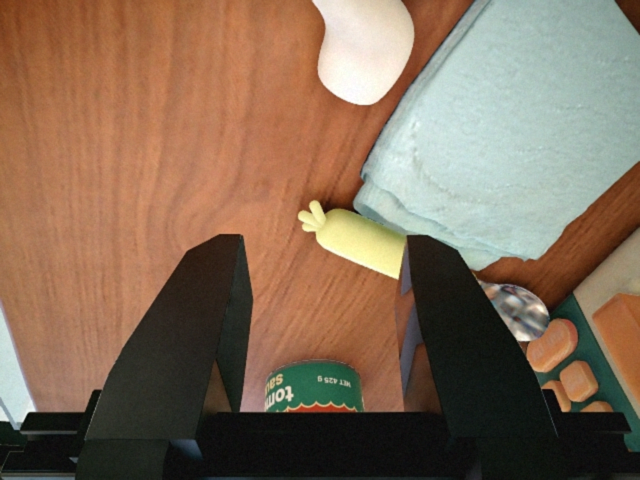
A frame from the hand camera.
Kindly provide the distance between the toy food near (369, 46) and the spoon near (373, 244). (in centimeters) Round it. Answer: Looks like 9cm.
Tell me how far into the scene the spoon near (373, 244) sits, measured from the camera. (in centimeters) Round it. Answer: About 20cm.
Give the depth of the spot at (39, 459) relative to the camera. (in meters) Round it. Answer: Around 0.07m.
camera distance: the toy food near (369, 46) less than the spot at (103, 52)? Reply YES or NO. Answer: YES
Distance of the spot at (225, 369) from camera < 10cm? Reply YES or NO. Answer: YES
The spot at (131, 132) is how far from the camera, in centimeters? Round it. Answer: 17cm.
